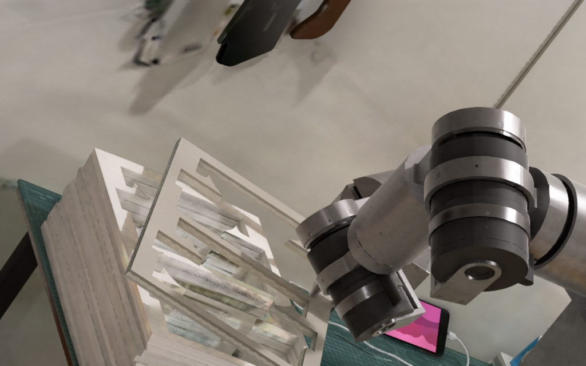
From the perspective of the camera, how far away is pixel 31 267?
2873mm

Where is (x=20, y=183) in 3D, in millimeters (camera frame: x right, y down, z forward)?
(-379, 0, 2838)

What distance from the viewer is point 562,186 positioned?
199.9 cm

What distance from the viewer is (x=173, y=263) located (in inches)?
101.76

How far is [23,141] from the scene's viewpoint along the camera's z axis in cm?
282.8

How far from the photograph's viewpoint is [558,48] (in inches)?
117.98

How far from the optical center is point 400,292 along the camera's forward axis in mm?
2226

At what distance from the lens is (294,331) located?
2.623 metres

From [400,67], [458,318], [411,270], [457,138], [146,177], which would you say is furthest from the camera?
[458,318]

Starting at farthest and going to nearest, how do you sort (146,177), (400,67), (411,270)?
(400,67) → (146,177) → (411,270)

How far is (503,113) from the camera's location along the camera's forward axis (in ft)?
6.497

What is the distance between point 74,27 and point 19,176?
0.248m

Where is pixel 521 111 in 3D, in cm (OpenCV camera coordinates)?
(34.2, -10.7, 304.6)

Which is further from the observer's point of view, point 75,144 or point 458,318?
point 458,318

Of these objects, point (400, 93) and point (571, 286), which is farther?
point (400, 93)

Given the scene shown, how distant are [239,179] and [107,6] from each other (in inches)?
11.62

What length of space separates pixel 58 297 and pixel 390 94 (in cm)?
61.5

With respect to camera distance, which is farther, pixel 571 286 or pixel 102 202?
pixel 102 202

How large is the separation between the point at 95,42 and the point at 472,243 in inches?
39.40

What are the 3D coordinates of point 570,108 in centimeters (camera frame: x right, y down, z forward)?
(41.8, -11.3, 306.8)

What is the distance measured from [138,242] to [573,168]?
909 mm

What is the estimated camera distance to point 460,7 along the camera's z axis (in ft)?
9.534

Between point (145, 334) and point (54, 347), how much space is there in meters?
0.676
